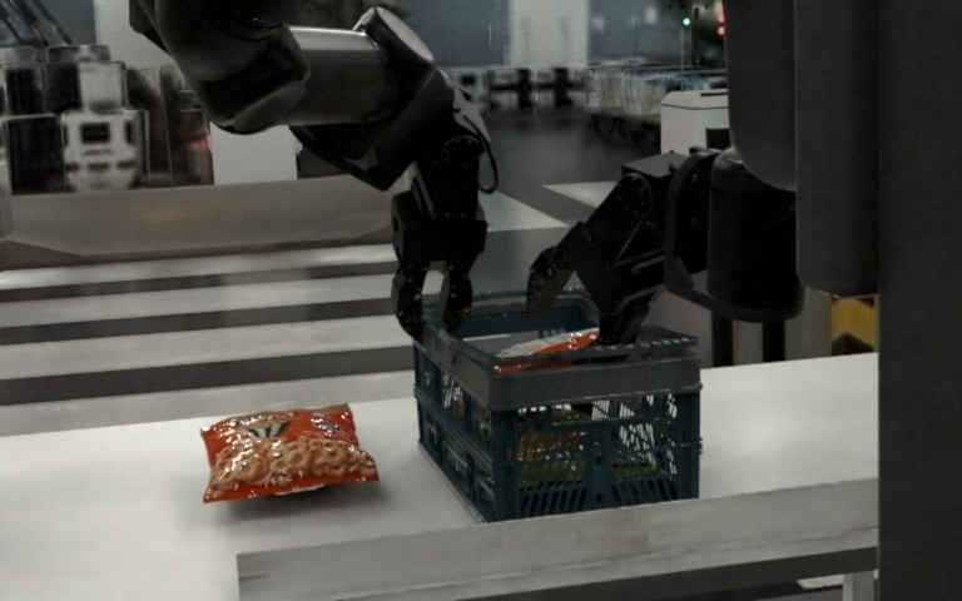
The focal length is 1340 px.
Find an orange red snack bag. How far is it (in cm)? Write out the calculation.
Position in the image: (289, 466)
Endpoints: (208, 460), (359, 442)
Apparent span = √((359 - 208)² + (460 - 442)²) = 152 px
Real span ≈ 15.3 cm
Depth = focal length · real span / apparent span = 1340 · 15.3 / 152 = 134.9 cm
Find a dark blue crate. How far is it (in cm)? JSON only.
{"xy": [665, 372], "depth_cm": 117.9}
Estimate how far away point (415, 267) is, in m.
1.28
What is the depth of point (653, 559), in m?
1.14
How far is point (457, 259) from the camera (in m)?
1.29
